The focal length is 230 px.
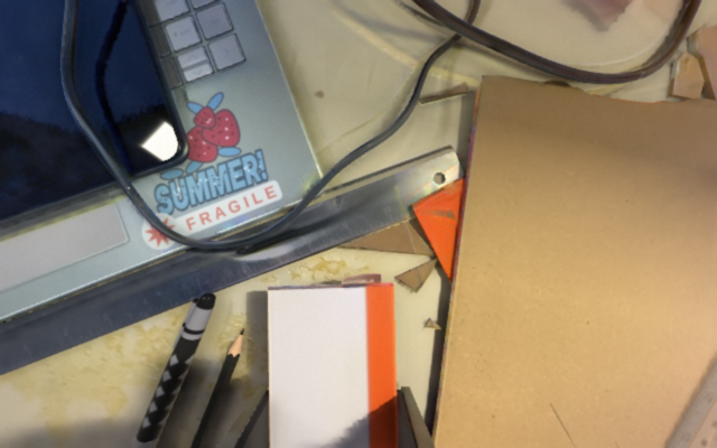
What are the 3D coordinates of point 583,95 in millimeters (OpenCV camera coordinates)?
(126, -72, 127)

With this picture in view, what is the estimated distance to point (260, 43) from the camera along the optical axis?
0.416 feet

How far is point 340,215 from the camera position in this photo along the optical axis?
0.136 metres

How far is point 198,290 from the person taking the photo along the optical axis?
0.136 metres

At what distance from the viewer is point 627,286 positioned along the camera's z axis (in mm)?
128

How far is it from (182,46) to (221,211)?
0.095 meters

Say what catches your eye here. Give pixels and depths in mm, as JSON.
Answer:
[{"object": "black cable", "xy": [283, 222], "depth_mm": 121}, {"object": "black pencil", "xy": [214, 401], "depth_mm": 130}, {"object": "metal ruler", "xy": [18, 336], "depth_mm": 136}, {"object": "white strip", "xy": [348, 334], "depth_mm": 105}, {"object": "brown card scrap", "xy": [689, 75], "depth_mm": 135}, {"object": "orange card offcut", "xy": [440, 212], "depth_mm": 132}]

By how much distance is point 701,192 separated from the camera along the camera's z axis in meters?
0.128

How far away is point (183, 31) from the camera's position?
127 millimetres

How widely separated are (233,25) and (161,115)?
65 mm

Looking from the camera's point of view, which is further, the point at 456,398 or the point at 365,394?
the point at 456,398

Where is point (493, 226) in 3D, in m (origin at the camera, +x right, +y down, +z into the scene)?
(0.077, 0.002, 0.128)

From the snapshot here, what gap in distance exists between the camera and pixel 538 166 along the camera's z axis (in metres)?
0.128

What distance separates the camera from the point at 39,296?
12.6 centimetres

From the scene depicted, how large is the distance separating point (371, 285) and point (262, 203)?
7.4 centimetres

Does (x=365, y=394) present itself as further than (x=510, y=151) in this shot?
No

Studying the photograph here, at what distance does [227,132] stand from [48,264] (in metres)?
0.124
